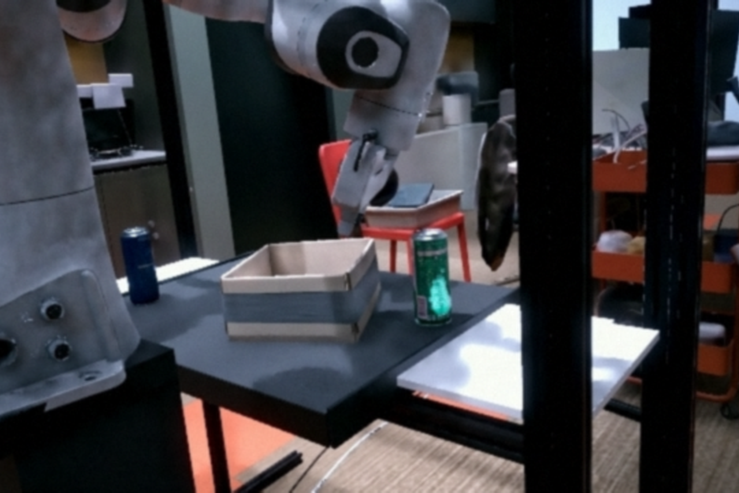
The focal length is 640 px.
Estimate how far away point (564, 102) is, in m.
0.583
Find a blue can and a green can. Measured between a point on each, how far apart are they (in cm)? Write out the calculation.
Blue can: pixel (144, 292), depth ≈ 114.1 cm
Green can: pixel (426, 310), depth ≈ 90.8 cm
Difference across the image ≈ 46.5 cm
Depth difference = 114.1 - 90.8 = 23.3 cm
Total distance = sqrt(difference across the image^2 + depth difference^2) = sqrt(46.5^2 + 23.3^2) = 52.0 cm
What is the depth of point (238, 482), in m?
1.809
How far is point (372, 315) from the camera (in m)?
0.984
